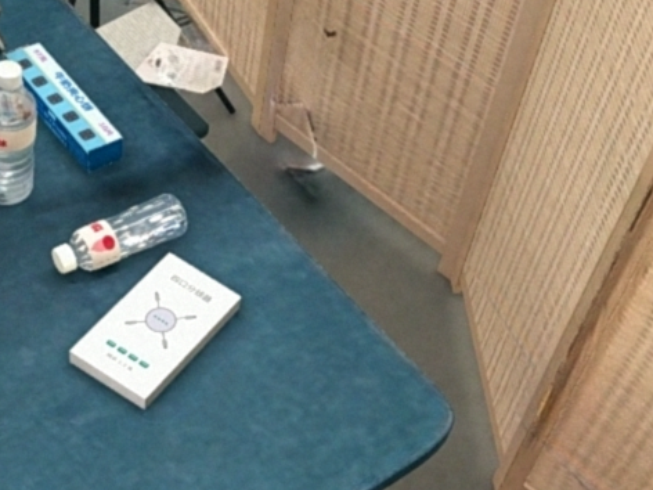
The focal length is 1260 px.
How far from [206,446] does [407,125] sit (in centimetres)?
116.4

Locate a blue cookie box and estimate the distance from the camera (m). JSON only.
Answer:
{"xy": [96, 148], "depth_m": 1.661}

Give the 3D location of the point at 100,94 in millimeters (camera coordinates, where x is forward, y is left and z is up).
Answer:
(1781, 316, 210)

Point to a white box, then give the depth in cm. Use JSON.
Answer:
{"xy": [186, 321], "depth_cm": 152.6}

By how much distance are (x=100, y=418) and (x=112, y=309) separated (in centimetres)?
14.1

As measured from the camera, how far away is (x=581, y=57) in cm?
192.8

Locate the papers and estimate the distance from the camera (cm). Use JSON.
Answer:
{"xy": [165, 71], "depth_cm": 222.5}

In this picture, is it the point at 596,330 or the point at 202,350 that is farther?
the point at 596,330

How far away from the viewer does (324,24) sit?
248.4 cm

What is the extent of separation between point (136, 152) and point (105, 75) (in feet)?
0.507

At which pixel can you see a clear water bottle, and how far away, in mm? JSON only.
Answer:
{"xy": [4, 175], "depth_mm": 1582}

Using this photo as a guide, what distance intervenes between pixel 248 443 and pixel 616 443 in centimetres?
79.5

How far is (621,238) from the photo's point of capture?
176.8 cm

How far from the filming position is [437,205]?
253.9 centimetres

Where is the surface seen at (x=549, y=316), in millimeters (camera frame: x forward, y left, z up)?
(2057, -366, -117)

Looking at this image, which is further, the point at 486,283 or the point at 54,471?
the point at 486,283

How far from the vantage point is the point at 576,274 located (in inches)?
76.55

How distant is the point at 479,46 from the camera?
87.90 inches

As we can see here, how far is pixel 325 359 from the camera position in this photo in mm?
1549

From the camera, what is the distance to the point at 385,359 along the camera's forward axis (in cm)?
156.1
